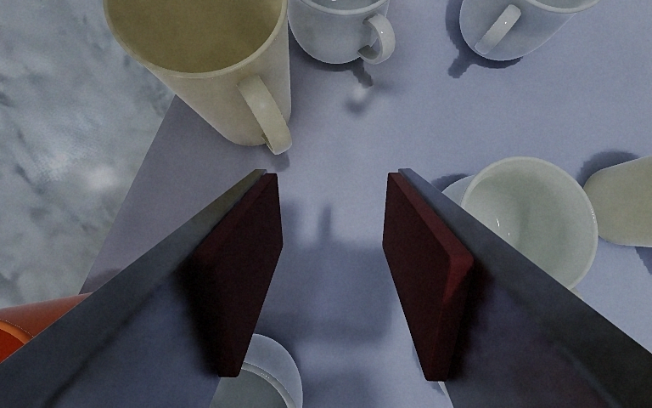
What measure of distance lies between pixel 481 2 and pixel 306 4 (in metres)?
0.139

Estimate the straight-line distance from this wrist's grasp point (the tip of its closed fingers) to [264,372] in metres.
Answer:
0.110

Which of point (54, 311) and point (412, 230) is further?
point (54, 311)

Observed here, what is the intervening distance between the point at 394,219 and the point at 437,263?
0.027m

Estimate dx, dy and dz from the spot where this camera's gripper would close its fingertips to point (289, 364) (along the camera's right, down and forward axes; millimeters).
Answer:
(-25, 102, 94)

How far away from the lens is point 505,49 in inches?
8.35

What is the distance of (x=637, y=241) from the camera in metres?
0.200

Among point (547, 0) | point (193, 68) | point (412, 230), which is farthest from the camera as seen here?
point (547, 0)

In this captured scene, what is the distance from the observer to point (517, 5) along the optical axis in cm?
18.1

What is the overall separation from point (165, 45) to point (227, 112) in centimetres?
5.7

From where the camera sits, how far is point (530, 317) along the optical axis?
2.3cm

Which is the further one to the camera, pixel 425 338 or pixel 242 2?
pixel 242 2

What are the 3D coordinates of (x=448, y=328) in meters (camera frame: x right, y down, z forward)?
(0.017, 0.017, 0.037)

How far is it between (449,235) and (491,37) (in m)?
0.214

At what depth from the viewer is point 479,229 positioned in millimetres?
38

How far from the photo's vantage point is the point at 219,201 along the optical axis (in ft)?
0.163

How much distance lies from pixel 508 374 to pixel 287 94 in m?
0.188

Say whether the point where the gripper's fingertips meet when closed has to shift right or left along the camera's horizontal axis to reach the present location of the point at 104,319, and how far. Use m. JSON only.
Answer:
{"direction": "left", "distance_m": 0.022}

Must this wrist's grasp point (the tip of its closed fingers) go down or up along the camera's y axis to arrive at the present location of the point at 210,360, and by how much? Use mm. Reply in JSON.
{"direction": "down", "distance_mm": 21}

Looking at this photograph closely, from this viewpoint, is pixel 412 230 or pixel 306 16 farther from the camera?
pixel 306 16

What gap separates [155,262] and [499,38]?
0.241 m

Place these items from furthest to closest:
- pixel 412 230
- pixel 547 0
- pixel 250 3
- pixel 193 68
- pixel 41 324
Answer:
pixel 547 0, pixel 193 68, pixel 250 3, pixel 41 324, pixel 412 230

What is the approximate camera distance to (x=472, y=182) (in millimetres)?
154

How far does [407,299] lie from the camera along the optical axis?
5.1 cm

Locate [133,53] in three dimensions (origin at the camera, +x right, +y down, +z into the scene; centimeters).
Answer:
(-8.3, -6.5, 11.3)

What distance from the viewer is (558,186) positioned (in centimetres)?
16.3

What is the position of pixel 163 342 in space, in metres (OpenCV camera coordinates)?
(-0.018, 0.015, 0.028)
